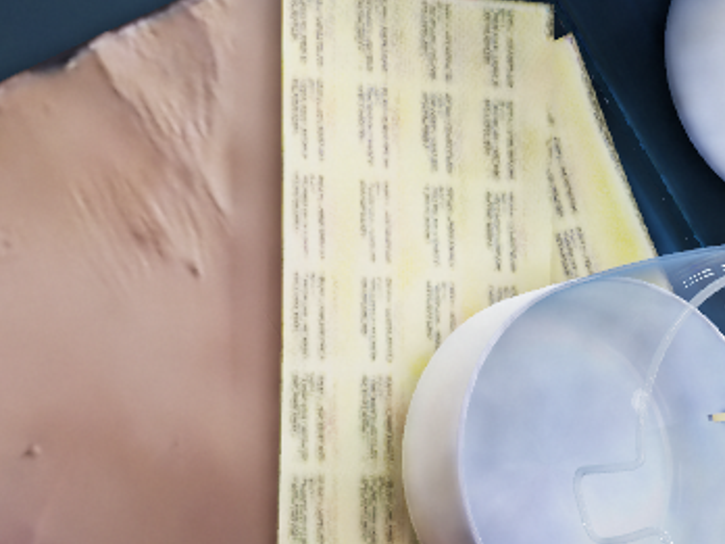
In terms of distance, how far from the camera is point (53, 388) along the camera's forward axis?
0.720 meters

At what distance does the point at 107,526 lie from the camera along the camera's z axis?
0.720m

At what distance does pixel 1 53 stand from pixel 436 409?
26.3 centimetres

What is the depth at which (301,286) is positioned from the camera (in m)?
0.772

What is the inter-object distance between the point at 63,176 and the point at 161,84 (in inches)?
2.68

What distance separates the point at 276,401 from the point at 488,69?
0.209 metres

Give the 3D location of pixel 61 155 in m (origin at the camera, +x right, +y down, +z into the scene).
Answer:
(-0.141, -0.055, 0.738)

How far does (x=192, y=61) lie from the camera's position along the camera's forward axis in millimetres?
772

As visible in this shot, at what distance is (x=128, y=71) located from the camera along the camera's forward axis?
0.758m

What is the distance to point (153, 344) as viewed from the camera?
0.742 meters

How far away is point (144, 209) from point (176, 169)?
26 mm

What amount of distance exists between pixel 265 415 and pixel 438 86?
0.193 metres

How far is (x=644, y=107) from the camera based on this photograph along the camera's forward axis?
88.3 cm

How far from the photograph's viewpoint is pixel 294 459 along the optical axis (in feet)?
2.485

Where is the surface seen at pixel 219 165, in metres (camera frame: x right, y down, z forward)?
(-0.070, -0.052, 0.770)

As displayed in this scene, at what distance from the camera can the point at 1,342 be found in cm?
71.3

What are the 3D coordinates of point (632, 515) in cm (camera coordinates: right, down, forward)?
(14.1, 12.7, 82.1)

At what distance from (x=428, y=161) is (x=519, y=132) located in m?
0.055
